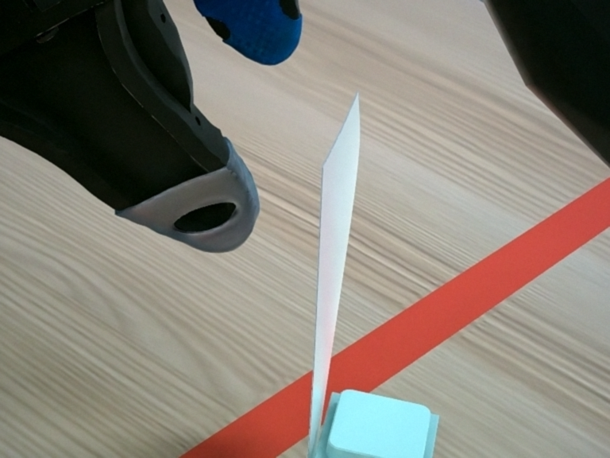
Query: which is deeper pixel (519, 189) or pixel (51, 328)
Result: Pixel (519, 189).
Query: which is nearer, pixel (538, 258) or pixel (396, 69)
Result: Pixel (538, 258).
Query: please estimate depth for pixel (206, 382)
Result: Roughly 0.516 m.
Query: Tell me if pixel (14, 273) is beyond 0.2 m from the camera.
Result: Yes.
